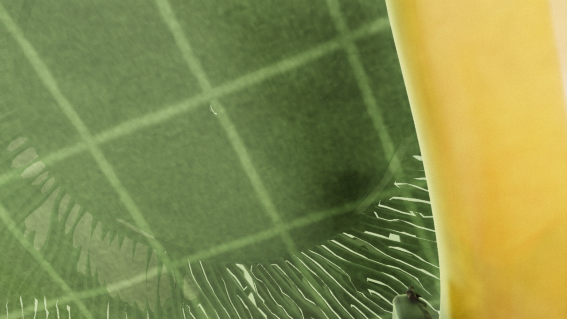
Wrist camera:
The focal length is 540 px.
depth at pixel (438, 158) ... 0.078 m.
camera-to-pixel (487, 294) distance ... 0.084 m.
spatial distance pixel (560, 161) to pixel (487, 294) ... 0.026 m.
pixel (425, 90) z-depth ... 0.072 m.
pixel (560, 161) depth from viewpoint ... 0.069 m.
